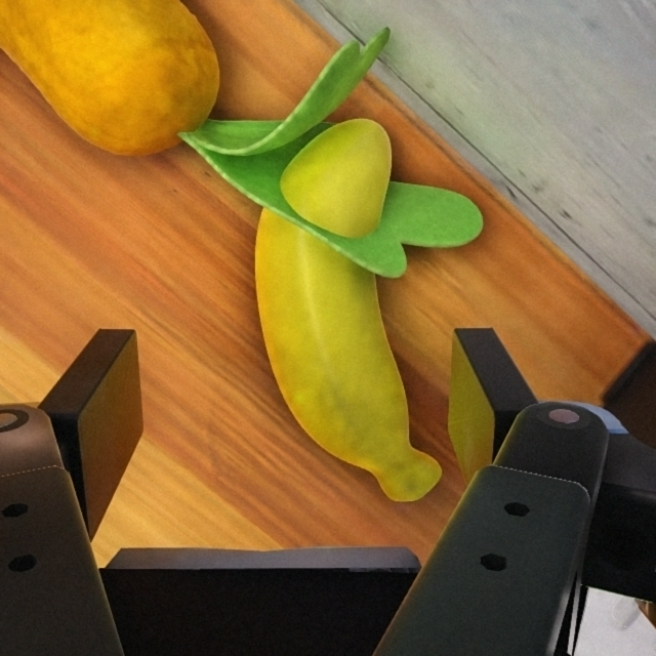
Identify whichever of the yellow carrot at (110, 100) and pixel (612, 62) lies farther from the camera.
The yellow carrot at (110, 100).
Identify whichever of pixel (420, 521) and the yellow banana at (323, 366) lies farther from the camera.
Pixel (420, 521).
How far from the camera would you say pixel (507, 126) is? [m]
0.18 metres.
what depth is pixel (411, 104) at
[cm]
21 centimetres.
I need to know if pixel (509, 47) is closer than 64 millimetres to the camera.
No.
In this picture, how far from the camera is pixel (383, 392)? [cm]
18 centimetres.
